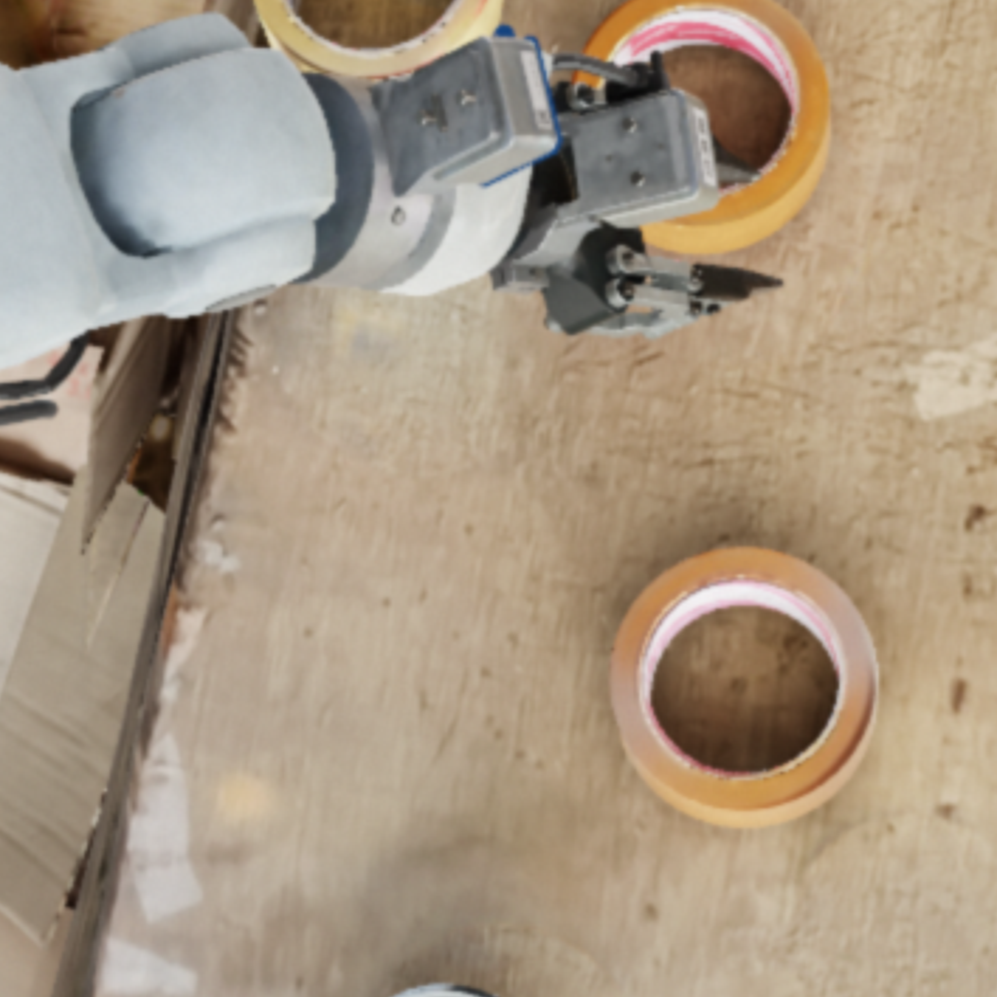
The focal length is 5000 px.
Before I do anything, I need to know how wide the orange-brown tape roll seen at (806, 792) is. [cm]
10 cm
Where along the depth axis is the orange-brown tape roll seen at (806, 792), counting from the camera, in cm?
193 cm
